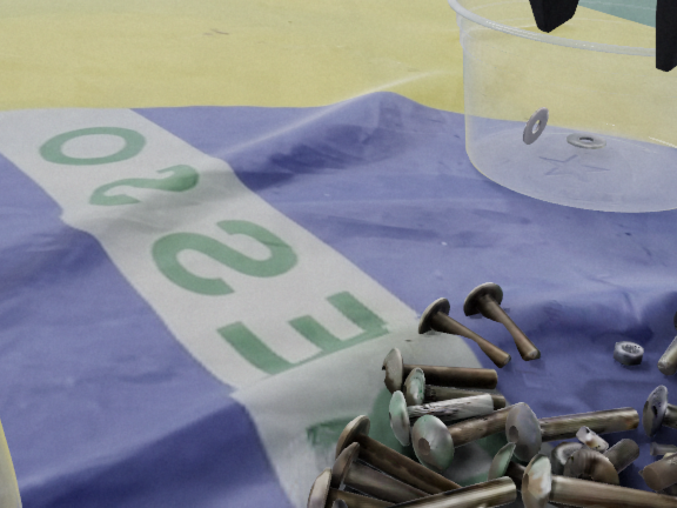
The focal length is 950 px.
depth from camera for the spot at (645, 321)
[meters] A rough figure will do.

0.26 m

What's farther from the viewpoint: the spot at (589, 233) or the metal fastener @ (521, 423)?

the spot at (589, 233)

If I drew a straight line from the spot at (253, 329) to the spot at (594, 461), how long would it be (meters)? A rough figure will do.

0.10 m

